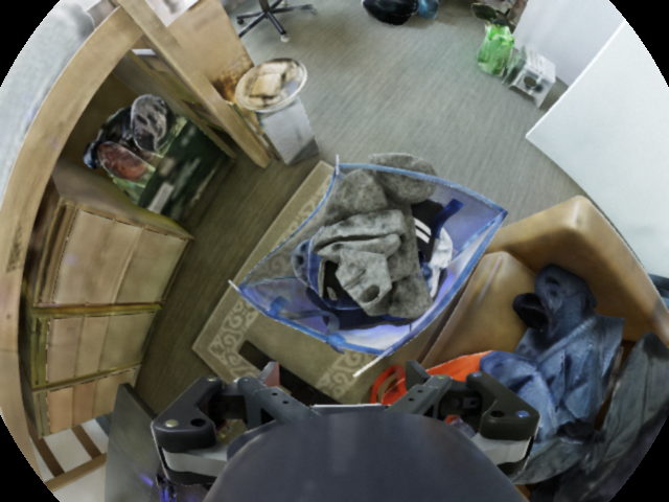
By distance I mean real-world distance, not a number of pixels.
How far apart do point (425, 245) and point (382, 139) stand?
0.728m

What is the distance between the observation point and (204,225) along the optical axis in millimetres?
1117

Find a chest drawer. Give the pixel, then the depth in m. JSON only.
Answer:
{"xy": [152, 269], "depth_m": 0.914}

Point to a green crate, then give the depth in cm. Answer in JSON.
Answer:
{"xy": [195, 167], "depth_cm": 92.9}

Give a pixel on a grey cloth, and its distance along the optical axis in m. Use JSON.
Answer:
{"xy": [350, 244], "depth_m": 0.429}

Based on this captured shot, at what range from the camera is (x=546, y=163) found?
94.7cm

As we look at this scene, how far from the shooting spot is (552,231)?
1.207 feet

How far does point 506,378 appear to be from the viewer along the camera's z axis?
1.231 ft

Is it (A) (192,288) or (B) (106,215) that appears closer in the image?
(B) (106,215)

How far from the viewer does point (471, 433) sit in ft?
1.182

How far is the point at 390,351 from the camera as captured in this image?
37.6 centimetres

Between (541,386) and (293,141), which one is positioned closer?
(541,386)

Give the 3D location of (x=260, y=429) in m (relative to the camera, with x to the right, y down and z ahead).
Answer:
(-0.026, 0.063, 0.073)

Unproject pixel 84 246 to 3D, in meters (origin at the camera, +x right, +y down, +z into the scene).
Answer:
(-0.806, -0.015, 0.546)

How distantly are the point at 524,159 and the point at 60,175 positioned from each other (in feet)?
6.405

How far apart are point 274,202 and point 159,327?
2.948 ft

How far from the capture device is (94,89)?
0.966 ft

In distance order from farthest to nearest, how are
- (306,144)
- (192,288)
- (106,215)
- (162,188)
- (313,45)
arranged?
(313,45) → (192,288) → (306,144) → (162,188) → (106,215)

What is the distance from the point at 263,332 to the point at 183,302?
454 mm

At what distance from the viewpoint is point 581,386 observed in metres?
0.246
